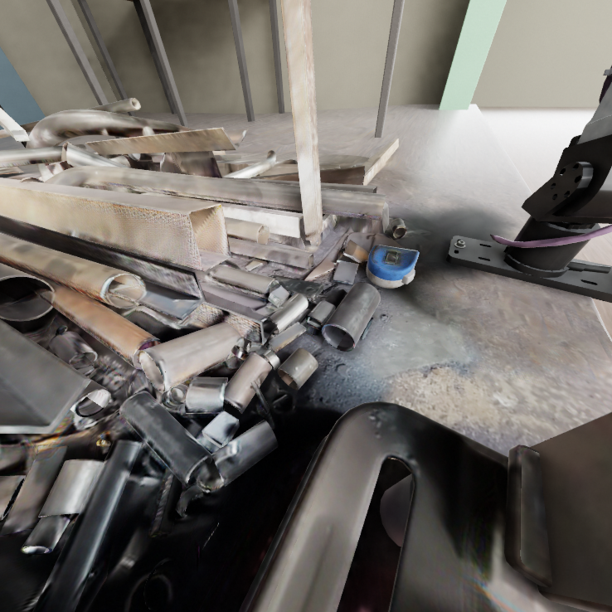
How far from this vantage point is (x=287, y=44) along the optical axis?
0.222 metres

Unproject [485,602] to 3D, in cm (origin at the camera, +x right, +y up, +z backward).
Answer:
(5.9, -9.7, -7.4)

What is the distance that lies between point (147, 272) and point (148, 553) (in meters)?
0.220

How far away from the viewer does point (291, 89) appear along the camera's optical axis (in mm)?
241

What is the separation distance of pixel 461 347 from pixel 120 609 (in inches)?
11.60

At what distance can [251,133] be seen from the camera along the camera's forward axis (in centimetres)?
140.4

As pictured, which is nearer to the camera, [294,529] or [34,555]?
[294,529]

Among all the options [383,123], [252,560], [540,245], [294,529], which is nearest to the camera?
[294,529]

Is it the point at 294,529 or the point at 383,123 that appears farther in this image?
the point at 383,123

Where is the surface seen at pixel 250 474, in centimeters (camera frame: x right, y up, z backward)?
(-3.8, -11.5, -15.6)

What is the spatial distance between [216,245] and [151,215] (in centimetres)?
6.9

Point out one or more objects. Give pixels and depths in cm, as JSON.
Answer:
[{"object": "dark pipe", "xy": [80, 561], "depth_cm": 12.4}, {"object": "long beige bar", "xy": [298, 75], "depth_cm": 23.1}, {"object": "metal pipe", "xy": [116, 177], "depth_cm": 44.5}]

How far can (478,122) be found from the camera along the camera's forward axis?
1.192 meters

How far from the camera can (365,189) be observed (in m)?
0.354

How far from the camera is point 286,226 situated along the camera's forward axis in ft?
1.188

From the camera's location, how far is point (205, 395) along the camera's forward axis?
17.5 cm

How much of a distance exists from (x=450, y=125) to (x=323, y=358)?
149.9 cm

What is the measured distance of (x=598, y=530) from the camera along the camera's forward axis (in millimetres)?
65
